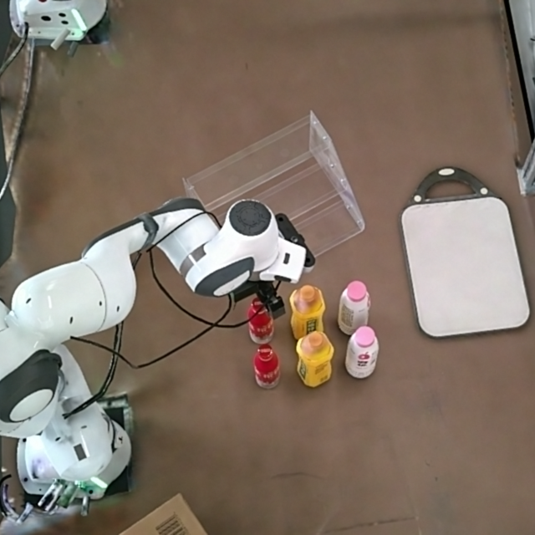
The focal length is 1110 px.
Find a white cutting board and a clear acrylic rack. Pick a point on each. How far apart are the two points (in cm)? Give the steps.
White cutting board: pixel (445, 293), depth: about 238.4 cm
Clear acrylic rack: pixel (254, 171), depth: about 232.1 cm
Gap across the image: about 48.1 cm
Depth gap = 238.4 - 232.1 = 6.3 cm
Distance = sqrt(gap across the image^2 + depth gap^2) = sqrt(48.1^2 + 6.3^2) = 48.5 cm
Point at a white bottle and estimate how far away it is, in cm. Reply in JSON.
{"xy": [364, 359], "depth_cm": 219.2}
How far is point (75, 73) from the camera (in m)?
2.578
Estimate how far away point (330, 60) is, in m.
2.607
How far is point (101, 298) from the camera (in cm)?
162.8
